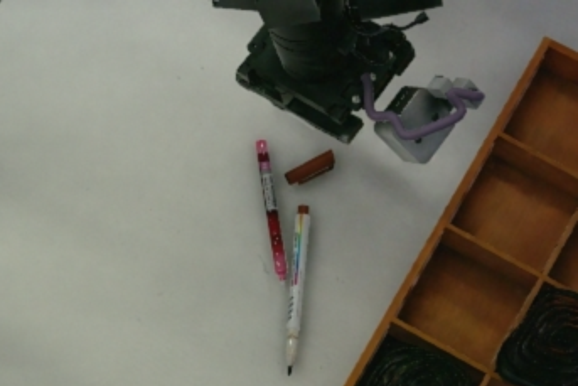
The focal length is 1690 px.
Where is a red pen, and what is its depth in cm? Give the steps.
Location: (268, 196)
Edge pixels: (260, 140), (284, 288)
Span in the image = √((284 − 260)² + (288 − 140)²) = 150 px
Real span ≈ 12.2 cm
Depth = focal length × real span / span in the image = 1690 × 12.2 / 150 = 137.5 cm
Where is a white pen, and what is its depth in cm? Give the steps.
Location: (304, 216)
Edge pixels: (289, 375), (303, 205)
Span in the image = √((303 − 289)² + (375 − 205)²) = 171 px
Real span ≈ 13.5 cm
Depth = focal length × real span / span in the image = 1690 × 13.5 / 171 = 133.4 cm
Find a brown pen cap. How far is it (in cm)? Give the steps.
Location: (300, 171)
Edge pixels: (286, 181), (333, 158)
Span in the image = √((333 − 286)² + (181 − 158)²) = 52 px
Real span ≈ 4.1 cm
Depth = focal length × real span / span in the image = 1690 × 4.1 / 52 = 133.2 cm
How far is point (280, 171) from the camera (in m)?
1.346
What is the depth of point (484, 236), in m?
1.314
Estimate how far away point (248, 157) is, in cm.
135.0
